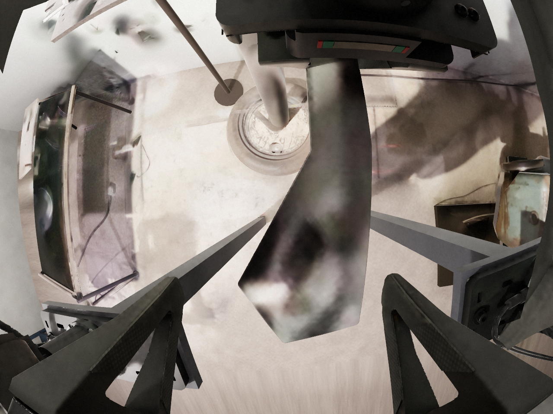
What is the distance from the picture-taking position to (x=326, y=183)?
5.76 inches

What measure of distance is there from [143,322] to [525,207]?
1142mm

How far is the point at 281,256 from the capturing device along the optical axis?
15.1cm

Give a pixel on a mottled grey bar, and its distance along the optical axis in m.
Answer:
[287, 265], 0.150 m

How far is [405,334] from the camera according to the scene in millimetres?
83

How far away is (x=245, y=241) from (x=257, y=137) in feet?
1.973

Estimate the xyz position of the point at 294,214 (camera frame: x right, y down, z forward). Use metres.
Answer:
(0.011, 0.005, 0.149)

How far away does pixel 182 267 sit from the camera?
420mm

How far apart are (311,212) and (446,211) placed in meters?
1.493

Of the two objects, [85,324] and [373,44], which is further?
[85,324]

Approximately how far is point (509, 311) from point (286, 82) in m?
1.263

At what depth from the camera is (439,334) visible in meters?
0.055

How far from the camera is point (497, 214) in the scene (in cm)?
79.0

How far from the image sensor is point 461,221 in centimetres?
124.8

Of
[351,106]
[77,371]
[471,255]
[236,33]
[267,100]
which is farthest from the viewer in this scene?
[267,100]

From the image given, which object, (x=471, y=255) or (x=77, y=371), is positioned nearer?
(x=77, y=371)

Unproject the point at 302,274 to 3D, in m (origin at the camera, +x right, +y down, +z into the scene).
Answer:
(0.016, 0.042, 0.150)

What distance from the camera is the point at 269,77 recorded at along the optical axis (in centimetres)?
58.9
